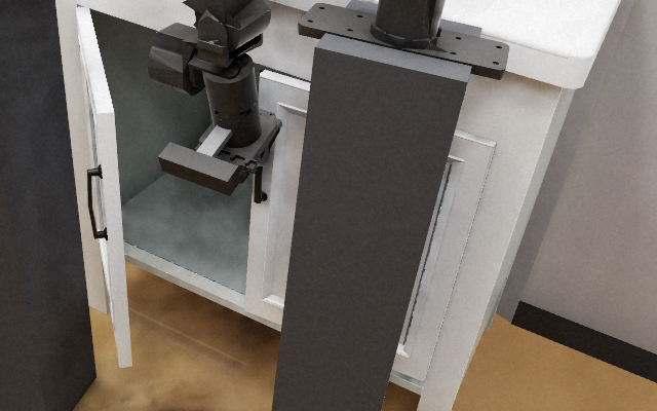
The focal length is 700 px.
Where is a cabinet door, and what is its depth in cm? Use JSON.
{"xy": [106, 217], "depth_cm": 86.6}
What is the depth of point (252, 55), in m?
0.92
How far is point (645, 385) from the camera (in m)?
1.39
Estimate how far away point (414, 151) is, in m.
0.66
